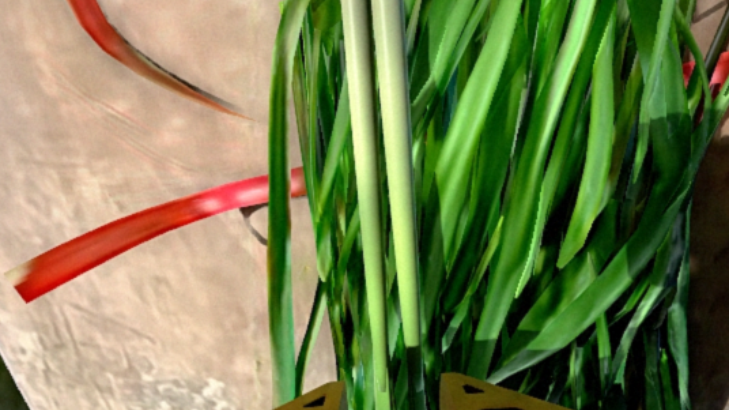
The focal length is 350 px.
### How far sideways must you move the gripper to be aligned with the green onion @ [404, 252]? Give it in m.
0.004 meters right

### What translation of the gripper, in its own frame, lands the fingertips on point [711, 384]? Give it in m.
0.149 meters right / 0.050 meters down / 0.034 meters forward

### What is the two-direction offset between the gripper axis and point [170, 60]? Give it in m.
0.083 meters left / 0.083 meters up

